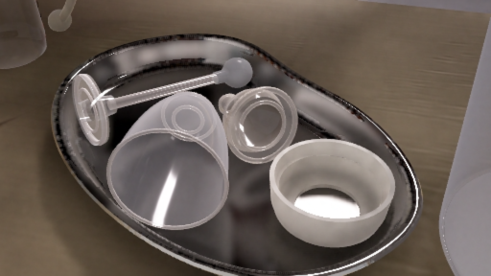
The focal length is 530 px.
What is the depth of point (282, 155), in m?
0.227
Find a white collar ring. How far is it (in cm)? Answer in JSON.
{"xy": [374, 194], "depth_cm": 23.0}
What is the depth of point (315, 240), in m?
0.206
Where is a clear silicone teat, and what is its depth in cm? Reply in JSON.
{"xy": [272, 127], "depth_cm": 26.7}
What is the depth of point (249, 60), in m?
0.314
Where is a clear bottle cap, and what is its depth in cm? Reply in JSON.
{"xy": [185, 153], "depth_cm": 25.4}
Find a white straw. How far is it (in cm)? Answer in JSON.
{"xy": [93, 116], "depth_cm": 25.3}
